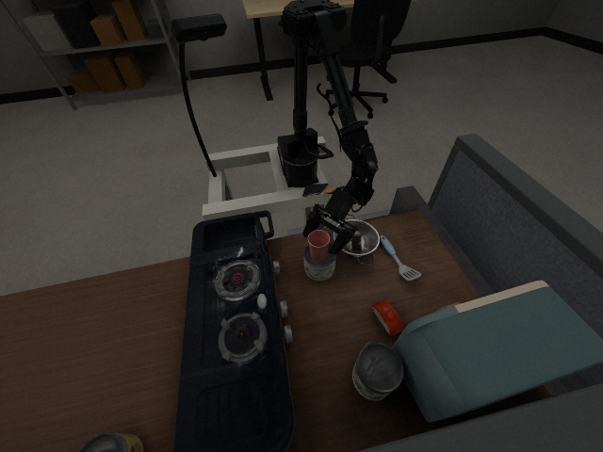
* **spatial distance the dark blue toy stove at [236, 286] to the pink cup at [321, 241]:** 18.4 centimeters
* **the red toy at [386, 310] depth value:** 45.6 centimeters
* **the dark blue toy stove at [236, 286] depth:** 48.0 centimeters
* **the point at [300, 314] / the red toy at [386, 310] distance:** 15.7 centimeters
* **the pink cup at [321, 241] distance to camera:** 51.7 centimeters
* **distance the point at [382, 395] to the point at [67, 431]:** 46.7 centimeters
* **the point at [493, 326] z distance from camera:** 31.3 centimeters
